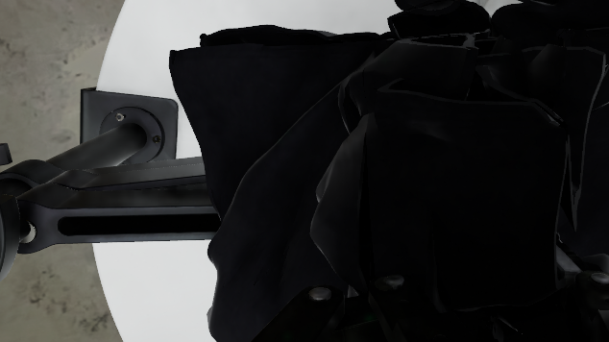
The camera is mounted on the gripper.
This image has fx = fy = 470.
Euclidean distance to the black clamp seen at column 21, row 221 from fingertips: 18.5 cm
